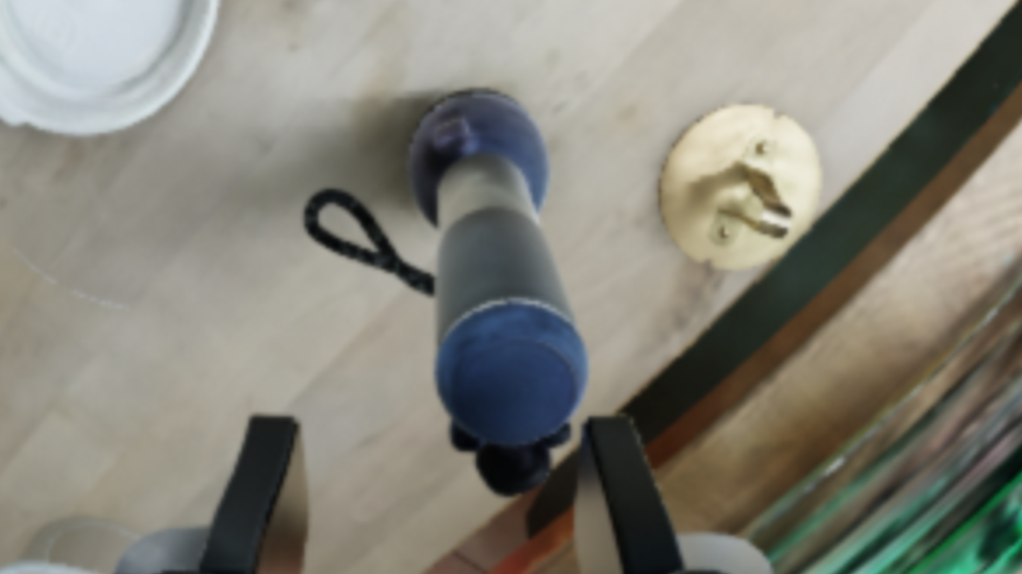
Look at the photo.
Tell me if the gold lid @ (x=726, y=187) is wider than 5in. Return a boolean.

False

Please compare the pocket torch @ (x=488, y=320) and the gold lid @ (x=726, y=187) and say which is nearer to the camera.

The pocket torch

